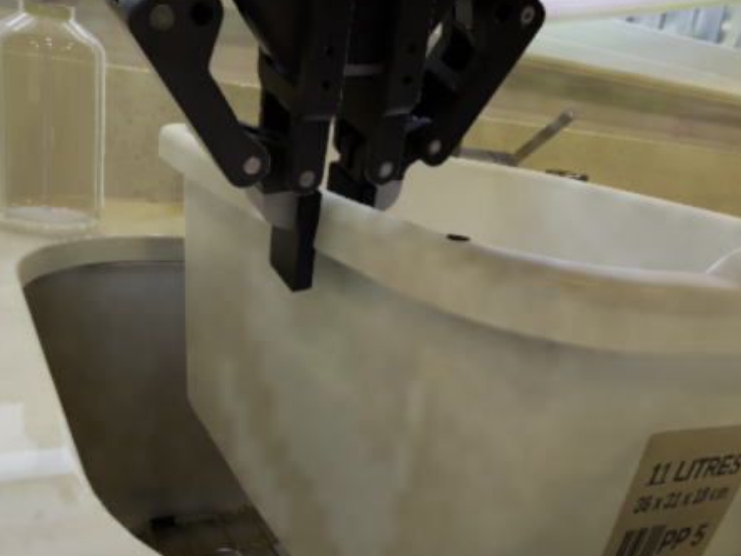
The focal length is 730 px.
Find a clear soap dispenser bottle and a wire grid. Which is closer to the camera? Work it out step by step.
Clear soap dispenser bottle: pixel (64, 82), depth ≈ 43.0 cm
Wire grid: pixel (159, 525), depth ≈ 56.1 cm
Comparison: 43.0 < 56.1
Closer to the camera: clear soap dispenser bottle
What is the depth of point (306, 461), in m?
0.304
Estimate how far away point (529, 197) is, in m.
0.567
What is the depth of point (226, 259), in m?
0.366
